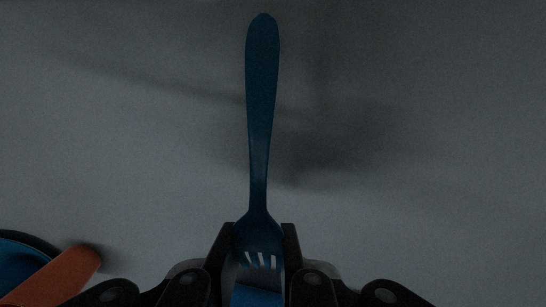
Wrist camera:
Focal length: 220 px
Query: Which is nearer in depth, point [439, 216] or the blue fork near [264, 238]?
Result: The blue fork near [264, 238] is closer to the camera.
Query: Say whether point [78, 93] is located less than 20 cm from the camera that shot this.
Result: yes
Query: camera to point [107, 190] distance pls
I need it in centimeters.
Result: I'd estimate 17 cm.
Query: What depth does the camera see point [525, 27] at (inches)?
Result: I'd say 5 in.
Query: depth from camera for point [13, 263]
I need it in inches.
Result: The depth is 8 in.
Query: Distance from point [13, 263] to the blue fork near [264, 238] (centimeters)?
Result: 25 cm or so.
